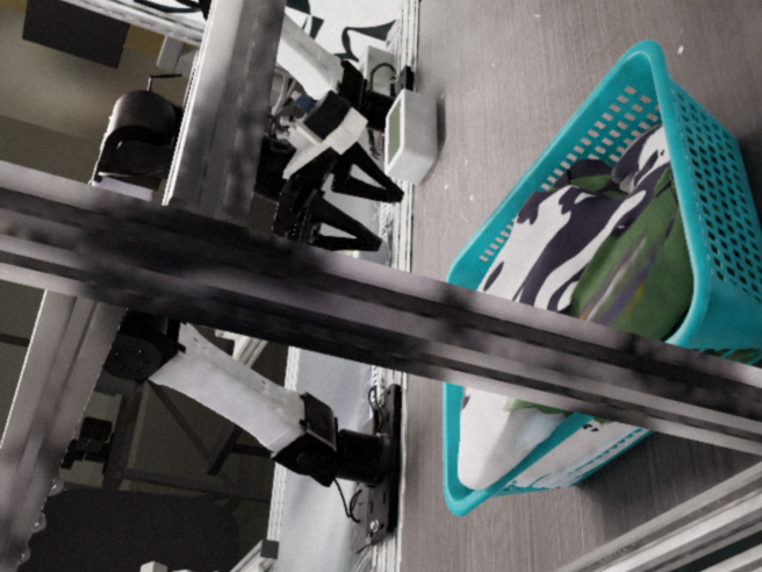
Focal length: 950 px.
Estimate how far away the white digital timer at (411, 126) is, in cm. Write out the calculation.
Physical span ≈ 14.1 cm
Edge pixels: (409, 182), (413, 91)
Span in the image = √((413 − 409)² + (182 − 91)²) = 91 px
Depth = focal length × physical span / span in the image = 950 × 14.1 / 91 = 147.2 cm
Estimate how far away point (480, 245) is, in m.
0.901
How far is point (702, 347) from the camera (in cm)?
60.3
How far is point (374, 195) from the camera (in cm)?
95.8
